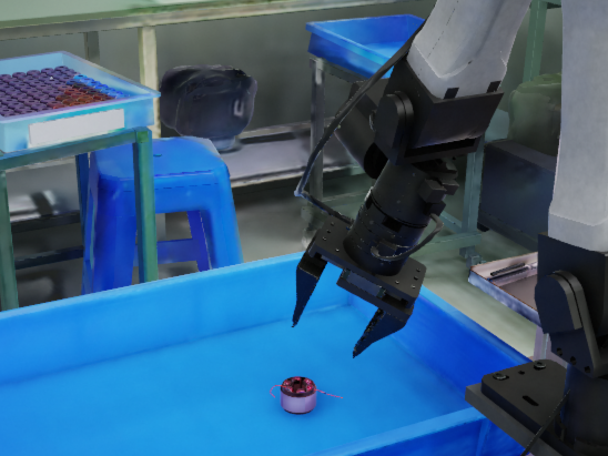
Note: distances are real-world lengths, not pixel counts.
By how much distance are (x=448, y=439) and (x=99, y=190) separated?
1.606m

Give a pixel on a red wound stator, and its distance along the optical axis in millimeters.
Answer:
[304, 389], 996 millimeters

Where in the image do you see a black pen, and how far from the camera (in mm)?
(518, 274), 987 mm

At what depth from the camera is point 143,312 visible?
3.551ft

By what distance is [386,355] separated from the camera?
1.096m

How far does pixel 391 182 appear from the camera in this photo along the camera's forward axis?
850 mm

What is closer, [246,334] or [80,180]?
[246,334]

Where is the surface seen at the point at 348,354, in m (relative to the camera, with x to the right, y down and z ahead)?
(0.049, 0.137, 1.096)

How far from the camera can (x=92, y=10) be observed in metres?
2.586

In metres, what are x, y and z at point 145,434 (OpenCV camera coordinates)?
(-0.149, 0.195, 0.948)

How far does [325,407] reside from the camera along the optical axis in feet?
3.271

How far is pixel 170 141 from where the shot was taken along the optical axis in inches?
101.21

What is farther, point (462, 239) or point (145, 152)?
point (462, 239)

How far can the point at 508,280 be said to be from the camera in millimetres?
980

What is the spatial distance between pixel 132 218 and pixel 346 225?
1.474 m

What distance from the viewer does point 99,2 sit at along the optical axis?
268.8cm

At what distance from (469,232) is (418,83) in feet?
7.019

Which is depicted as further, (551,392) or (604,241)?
(551,392)

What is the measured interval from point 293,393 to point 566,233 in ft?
1.283
